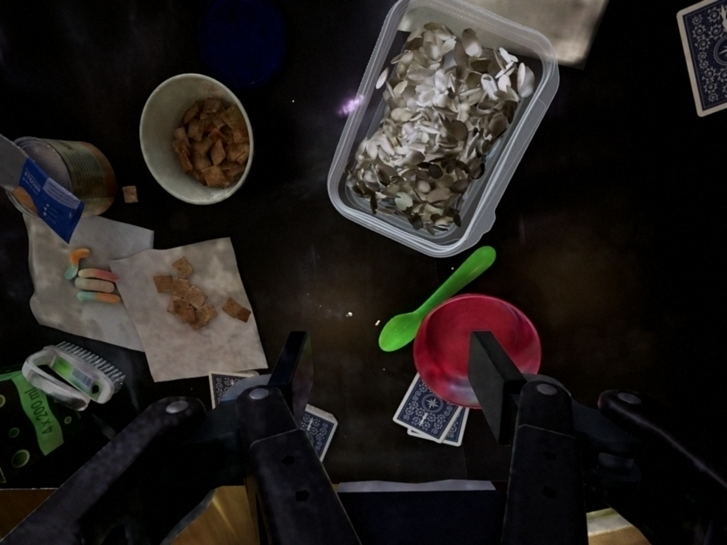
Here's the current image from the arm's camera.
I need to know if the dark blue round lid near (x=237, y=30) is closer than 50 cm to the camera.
Yes.
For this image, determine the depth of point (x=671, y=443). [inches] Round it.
Estimated at 3 in.
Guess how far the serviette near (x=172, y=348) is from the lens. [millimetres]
Depth: 489 mm.
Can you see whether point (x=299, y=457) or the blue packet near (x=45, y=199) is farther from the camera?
the blue packet near (x=45, y=199)
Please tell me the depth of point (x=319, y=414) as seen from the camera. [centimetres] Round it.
The camera is 47 cm from point (x=319, y=414).
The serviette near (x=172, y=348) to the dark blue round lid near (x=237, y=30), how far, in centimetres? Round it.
~37 cm
